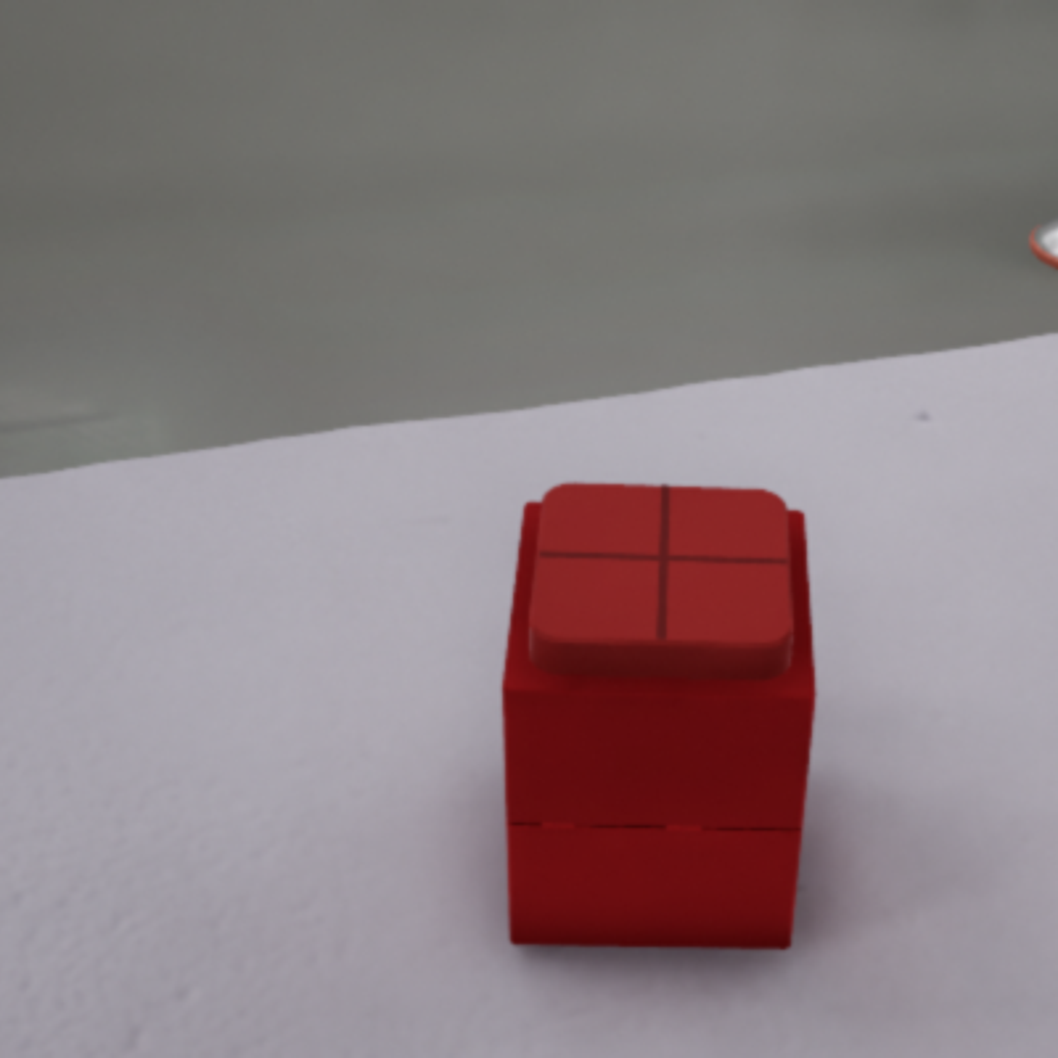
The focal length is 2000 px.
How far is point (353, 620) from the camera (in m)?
0.26
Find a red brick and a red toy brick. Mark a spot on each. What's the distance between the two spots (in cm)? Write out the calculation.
Red brick: at (588, 871), depth ≈ 21.4 cm
Red toy brick: at (625, 715), depth ≈ 20.0 cm
Difference across the image ≈ 1.9 cm
Depth difference = 21.4 − 20.0 = 1.4 cm
Distance = √(difference across the image² + depth difference²) = √(1.9² + 1.4²) = 2.4 cm
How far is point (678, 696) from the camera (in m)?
0.20
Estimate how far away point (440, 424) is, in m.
0.30
